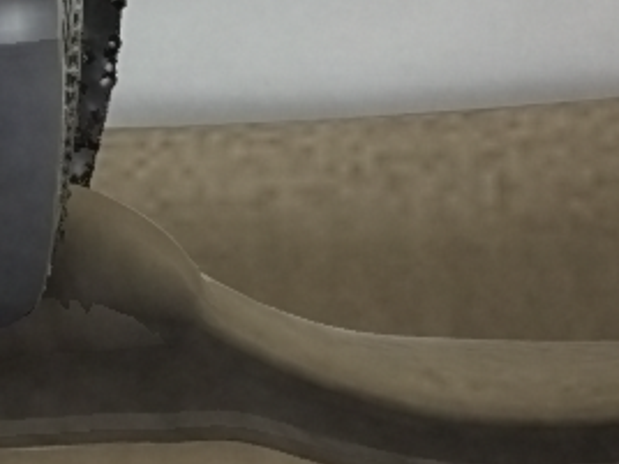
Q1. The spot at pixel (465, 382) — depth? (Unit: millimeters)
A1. 358

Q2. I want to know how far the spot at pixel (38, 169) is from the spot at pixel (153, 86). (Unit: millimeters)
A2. 152

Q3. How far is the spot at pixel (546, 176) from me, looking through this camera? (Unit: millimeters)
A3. 436

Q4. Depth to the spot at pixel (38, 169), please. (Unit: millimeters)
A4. 316

